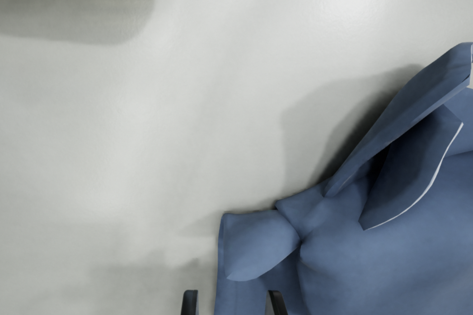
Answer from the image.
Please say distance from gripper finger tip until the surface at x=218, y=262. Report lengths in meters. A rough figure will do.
0.04 metres

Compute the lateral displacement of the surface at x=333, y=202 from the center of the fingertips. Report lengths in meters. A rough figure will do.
0.05 metres right

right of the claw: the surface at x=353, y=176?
yes

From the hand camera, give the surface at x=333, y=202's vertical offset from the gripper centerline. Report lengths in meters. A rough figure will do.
0.05 metres up

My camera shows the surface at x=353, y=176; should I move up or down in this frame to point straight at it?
up

